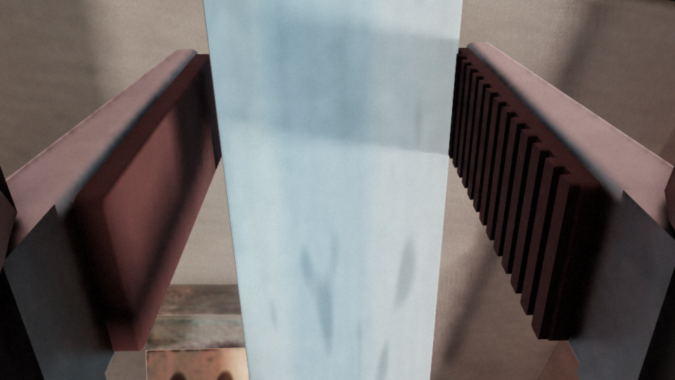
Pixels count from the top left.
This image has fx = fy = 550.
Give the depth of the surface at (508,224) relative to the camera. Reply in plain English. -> Approximately 2.8 in.
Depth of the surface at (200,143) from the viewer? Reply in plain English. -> I'd say 3.5 in.
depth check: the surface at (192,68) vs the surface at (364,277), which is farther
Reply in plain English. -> the surface at (364,277)
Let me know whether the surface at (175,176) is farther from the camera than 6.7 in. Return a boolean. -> False
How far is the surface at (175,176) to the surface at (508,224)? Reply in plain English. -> About 1.8 in, straight-line.
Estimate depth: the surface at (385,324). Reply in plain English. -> About 4.8 in from the camera.
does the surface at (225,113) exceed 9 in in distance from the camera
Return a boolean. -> False
